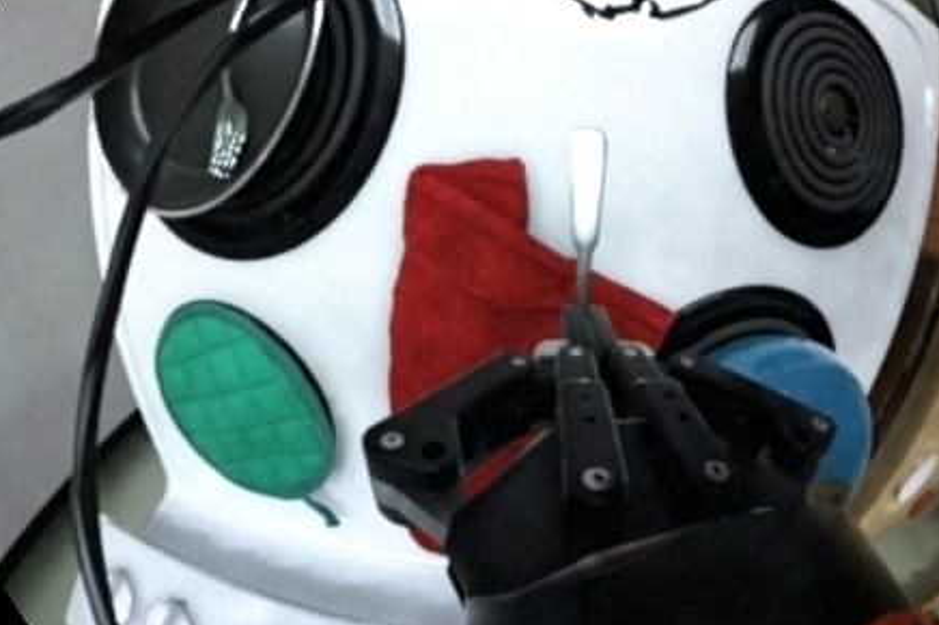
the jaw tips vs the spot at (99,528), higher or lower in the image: higher
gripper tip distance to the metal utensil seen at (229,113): 0.241 m
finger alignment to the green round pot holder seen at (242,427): left by 0.246 m and down by 0.124 m
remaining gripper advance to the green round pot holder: 0.055 m
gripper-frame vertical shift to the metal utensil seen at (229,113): up by 0.110 m
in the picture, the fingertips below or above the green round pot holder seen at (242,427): above
